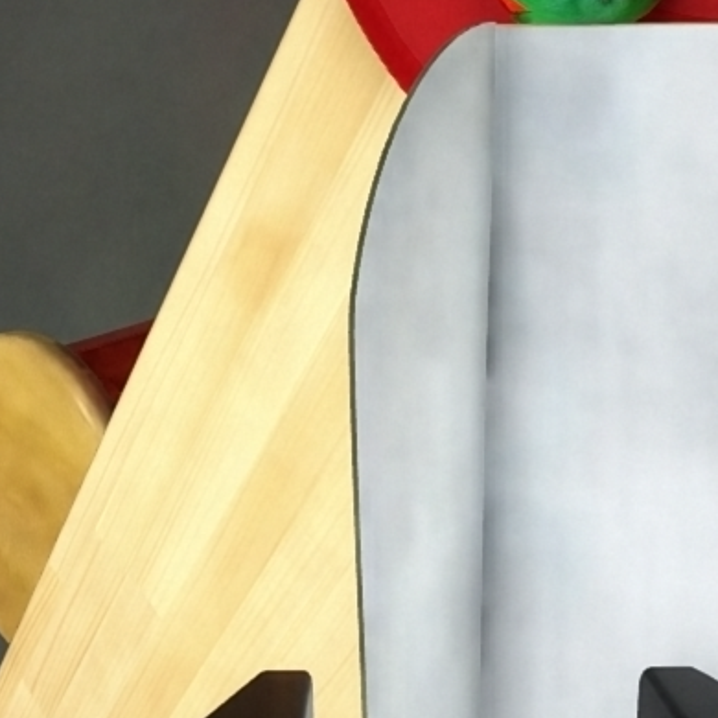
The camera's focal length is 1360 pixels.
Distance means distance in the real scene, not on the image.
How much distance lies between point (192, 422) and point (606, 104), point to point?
About 15.1 in.
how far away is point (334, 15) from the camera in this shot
About 16.0 in.
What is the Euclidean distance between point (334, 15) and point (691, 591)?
About 12.0 in.
